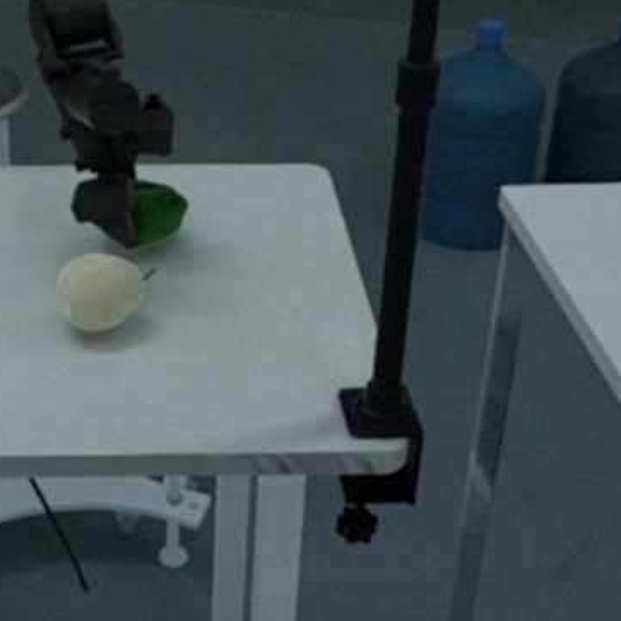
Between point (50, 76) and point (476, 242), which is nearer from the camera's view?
point (50, 76)

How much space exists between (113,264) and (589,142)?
1.976 meters

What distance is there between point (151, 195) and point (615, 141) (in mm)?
1831

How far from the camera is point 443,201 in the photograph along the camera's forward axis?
3.059 metres

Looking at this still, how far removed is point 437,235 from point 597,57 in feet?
1.741

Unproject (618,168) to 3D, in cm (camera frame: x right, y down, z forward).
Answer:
(68.5, -31.8, 308.1)

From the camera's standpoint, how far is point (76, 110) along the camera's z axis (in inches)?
51.74

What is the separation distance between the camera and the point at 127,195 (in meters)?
1.358

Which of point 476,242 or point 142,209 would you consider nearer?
point 142,209

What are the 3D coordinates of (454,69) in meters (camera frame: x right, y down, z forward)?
(0.313, -0.527, 2.970)

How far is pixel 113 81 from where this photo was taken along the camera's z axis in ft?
4.237

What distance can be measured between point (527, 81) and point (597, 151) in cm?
24.6

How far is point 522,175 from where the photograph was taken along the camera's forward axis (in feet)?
9.983

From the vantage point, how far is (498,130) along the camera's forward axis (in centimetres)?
294.9

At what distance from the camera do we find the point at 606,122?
119.44 inches

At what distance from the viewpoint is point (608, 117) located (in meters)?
3.027

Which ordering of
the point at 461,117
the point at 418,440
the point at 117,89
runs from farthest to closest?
the point at 461,117, the point at 117,89, the point at 418,440
